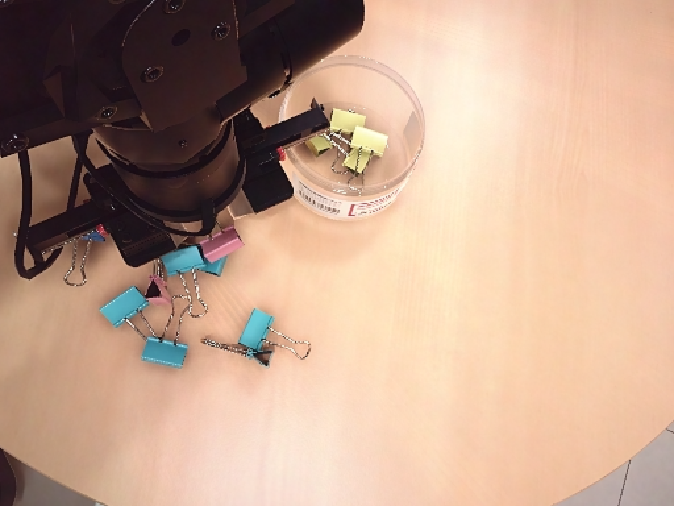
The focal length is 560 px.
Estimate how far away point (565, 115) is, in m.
0.49
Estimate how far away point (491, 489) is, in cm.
39.8
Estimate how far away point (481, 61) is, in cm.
48.1
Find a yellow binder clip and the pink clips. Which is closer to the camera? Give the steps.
Yellow binder clip: at (365, 140), depth ≈ 41.9 cm
Pink clips: at (220, 248), depth ≈ 37.6 cm
Compare the depths: 37.6 < 41.9
Answer: pink clips
